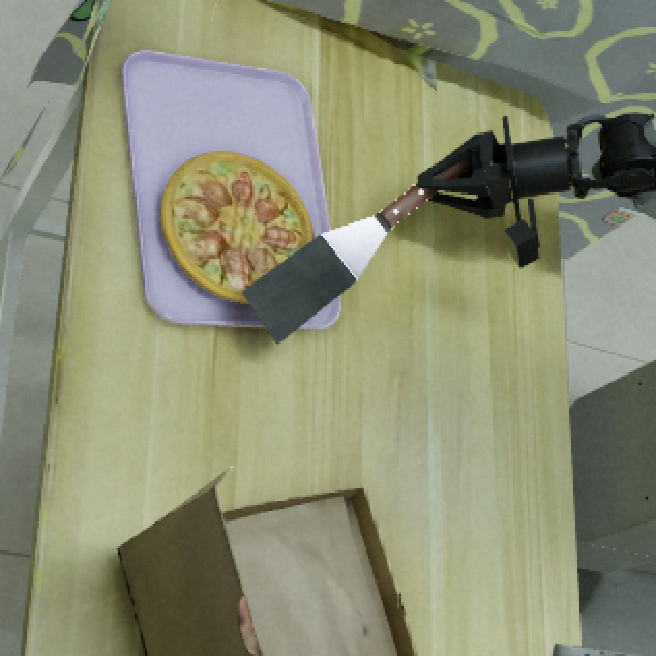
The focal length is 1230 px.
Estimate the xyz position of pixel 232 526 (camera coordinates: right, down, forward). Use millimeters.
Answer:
(-90, 187, 1151)

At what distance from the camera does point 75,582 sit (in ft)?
3.527

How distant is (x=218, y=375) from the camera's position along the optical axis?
1.218 meters

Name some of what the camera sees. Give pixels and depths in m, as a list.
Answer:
- metal spatula (286, 311): 1.210 m

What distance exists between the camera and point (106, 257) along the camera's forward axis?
3.967 feet

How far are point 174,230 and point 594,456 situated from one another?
56.5 centimetres

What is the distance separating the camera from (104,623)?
3.521 feet

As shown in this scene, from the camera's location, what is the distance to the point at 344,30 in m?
1.467

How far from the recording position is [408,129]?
57.37 inches

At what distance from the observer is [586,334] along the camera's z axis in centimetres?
250.3

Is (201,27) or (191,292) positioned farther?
(201,27)

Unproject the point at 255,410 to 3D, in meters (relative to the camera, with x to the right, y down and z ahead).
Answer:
(-0.072, 0.083, 1.223)

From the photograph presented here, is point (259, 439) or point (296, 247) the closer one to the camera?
point (259, 439)

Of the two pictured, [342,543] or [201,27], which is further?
[201,27]

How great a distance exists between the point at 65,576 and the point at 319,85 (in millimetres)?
641

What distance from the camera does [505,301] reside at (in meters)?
1.431

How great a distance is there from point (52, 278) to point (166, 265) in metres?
0.813

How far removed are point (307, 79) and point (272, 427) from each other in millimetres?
425
